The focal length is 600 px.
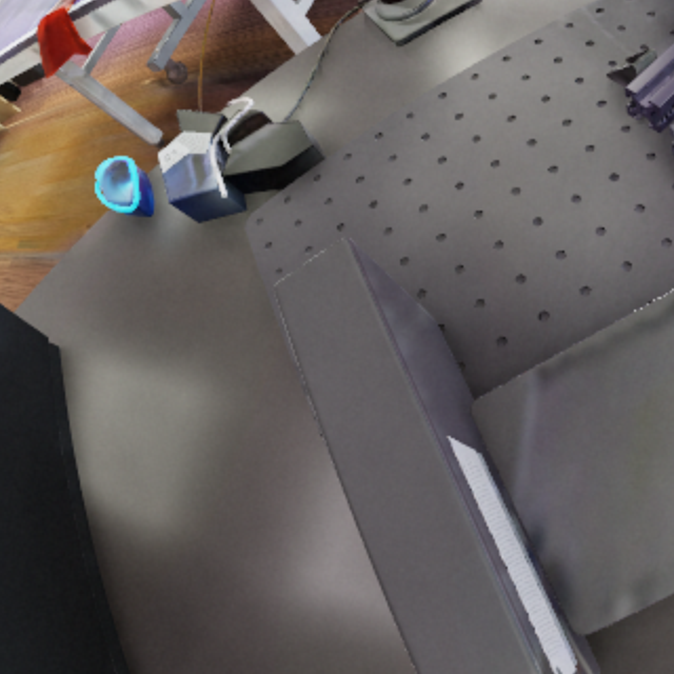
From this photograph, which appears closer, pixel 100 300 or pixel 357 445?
pixel 357 445

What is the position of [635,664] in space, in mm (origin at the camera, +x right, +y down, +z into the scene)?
(134, 150, 222)

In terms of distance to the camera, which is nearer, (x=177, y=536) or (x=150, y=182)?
(x=177, y=536)

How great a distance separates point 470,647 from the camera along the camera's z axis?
0.164m

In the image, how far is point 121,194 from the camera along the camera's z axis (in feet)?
1.654

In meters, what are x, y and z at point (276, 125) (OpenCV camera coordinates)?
(-0.048, -0.157, 0.430)

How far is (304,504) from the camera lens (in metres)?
0.343

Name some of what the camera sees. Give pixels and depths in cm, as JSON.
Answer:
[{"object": "blue cylinder", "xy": [133, 194], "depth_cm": 50.0}]

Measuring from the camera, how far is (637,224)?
28.3 centimetres

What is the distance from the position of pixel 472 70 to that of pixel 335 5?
1.761 metres

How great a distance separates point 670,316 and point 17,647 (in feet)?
1.272

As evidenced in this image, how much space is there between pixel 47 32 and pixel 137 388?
3.336ft

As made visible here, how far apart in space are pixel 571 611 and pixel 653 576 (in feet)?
0.118

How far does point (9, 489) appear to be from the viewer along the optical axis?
0.366m

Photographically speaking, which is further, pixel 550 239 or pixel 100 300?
pixel 100 300

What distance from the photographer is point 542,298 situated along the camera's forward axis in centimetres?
29.7

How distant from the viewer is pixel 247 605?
0.341m

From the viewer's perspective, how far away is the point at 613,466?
216 millimetres
